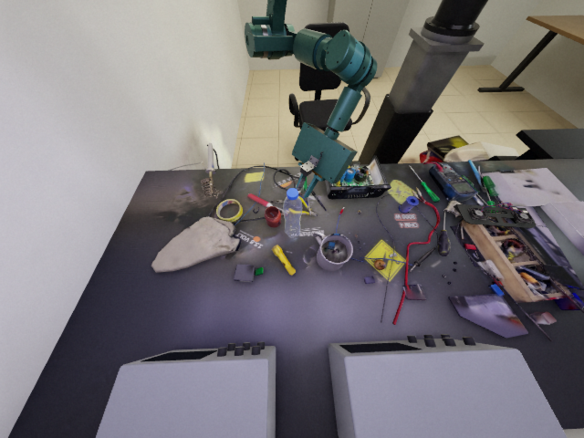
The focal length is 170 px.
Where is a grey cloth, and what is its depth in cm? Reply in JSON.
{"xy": [210, 242], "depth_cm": 54.6}
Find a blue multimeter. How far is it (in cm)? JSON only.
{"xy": [459, 189], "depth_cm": 62.2}
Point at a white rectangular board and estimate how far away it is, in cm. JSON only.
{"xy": [533, 192], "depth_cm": 65.6}
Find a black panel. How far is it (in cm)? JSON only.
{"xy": [478, 218], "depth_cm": 54.5}
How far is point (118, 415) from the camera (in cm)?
27.0
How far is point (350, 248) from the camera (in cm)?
46.7
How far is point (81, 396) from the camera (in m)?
0.39
